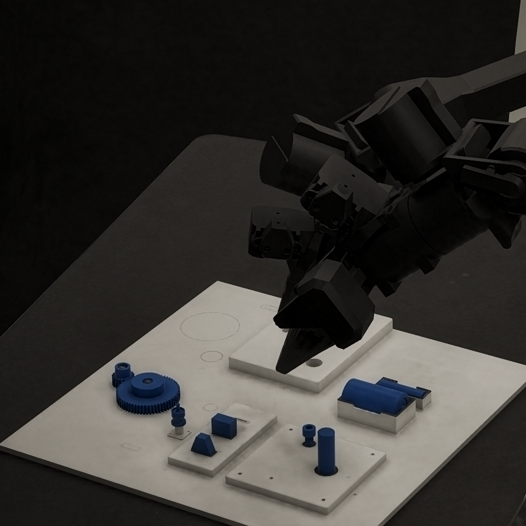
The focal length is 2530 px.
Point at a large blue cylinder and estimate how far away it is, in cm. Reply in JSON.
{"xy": [366, 400], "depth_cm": 243.0}
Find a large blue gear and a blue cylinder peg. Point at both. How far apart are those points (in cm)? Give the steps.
Large blue gear: at (134, 394), depth ≈ 247.1 cm
Blue cylinder peg: at (324, 463), depth ≈ 233.8 cm
Offset in the image plane ≈ 19.6 cm
Depth offset = 247.1 - 233.8 = 13.3 cm
Total distance = √(offset in the image plane² + depth offset²) = √(19.6² + 13.3²) = 23.7 cm
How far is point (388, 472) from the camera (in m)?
2.363
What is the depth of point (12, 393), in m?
2.513
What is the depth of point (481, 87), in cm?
225.9
